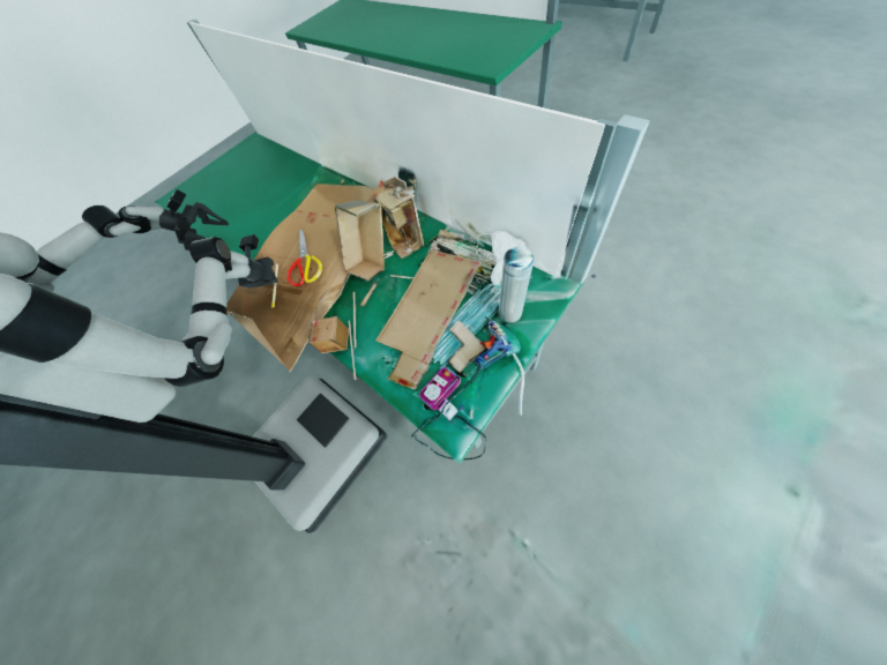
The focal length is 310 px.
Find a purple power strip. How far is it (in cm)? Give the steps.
Pixel: (445, 381)
Edge pixels: (424, 404), (455, 373)
Span in the image = √((455 − 424)² + (404 − 373)²) = 44 px
Actual span ≈ 11.0 cm
Distance from the camera = focal length × actual span / span in the image = 310 × 11.0 / 44 = 77.5 cm
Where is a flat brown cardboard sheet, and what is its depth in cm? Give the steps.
Pixel: (445, 282)
Edge pixels: (389, 379), (452, 255)
Span in the image = √((452 − 389)² + (379 − 255)²) = 139 px
Actual span ≈ 42.3 cm
Distance from the camera = focal length × actual span / span in the image = 310 × 42.3 / 139 = 94.3 cm
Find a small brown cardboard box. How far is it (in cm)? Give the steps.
Pixel: (325, 337)
Edge pixels: (308, 337), (348, 332)
Span in the image = √((348 − 308)² + (337 − 332)²) = 40 px
Actual span ≈ 11.0 cm
Distance from the camera = focal length × actual span / span in the image = 310 × 11.0 / 40 = 85.2 cm
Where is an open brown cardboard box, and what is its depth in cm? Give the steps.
Pixel: (364, 230)
Edge pixels: (357, 200), (365, 279)
Span in the image = √((365 − 357)² + (279 − 200)²) = 79 px
Actual span ≈ 22.7 cm
Distance from the camera = focal length × actual span / span in the image = 310 × 22.7 / 79 = 89.1 cm
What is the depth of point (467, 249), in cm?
99.3
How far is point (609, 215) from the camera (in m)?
0.683
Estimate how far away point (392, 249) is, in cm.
106.4
